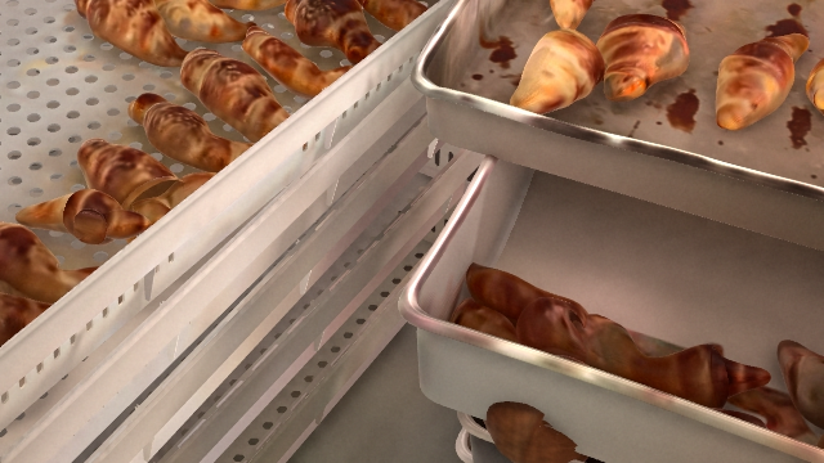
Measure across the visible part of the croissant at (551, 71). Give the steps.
Actual size ≈ 4.1 cm
Opposite edges: (527, 60), (592, 92)
Size in pixels = sqrt((592 - 527)^2 + (92 - 60)^2) = 72 px
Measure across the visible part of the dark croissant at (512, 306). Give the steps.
Actual size ≈ 6.8 cm
Opposite edges: (467, 287), (581, 337)
Size in pixels = sqrt((581 - 467)^2 + (337 - 287)^2) = 124 px
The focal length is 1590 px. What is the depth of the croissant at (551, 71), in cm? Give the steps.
Depth = focal length * actual size / size in pixels = 1590 * 4.1 / 72 = 90.5 cm
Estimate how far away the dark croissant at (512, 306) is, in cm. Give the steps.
Depth = focal length * actual size / size in pixels = 1590 * 6.8 / 124 = 87.2 cm
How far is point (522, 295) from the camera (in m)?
0.847
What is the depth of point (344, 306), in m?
1.013
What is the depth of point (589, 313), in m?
0.875
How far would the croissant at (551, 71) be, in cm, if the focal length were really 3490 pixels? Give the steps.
Depth = focal length * actual size / size in pixels = 3490 * 4.1 / 72 = 198.7 cm
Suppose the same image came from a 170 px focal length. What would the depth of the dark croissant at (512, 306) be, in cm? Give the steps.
Depth = focal length * actual size / size in pixels = 170 * 6.8 / 124 = 9.3 cm
